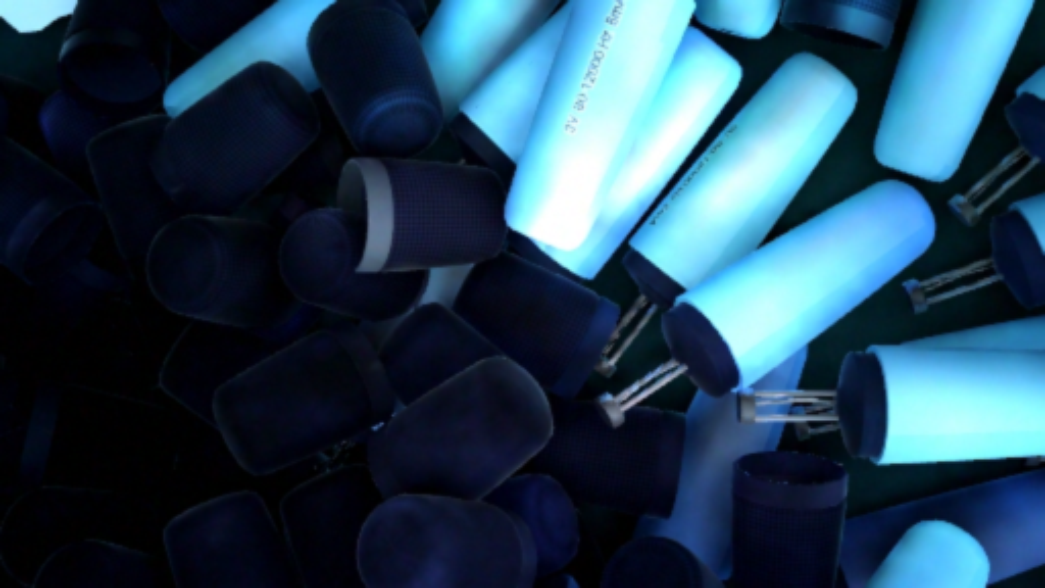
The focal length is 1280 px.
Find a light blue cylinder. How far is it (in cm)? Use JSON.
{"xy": [903, 417], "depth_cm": 37.4}
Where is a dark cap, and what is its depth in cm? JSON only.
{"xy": [229, 158], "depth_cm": 40.8}
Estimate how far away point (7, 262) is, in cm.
42.7
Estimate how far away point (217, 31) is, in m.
0.448
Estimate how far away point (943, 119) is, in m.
0.407
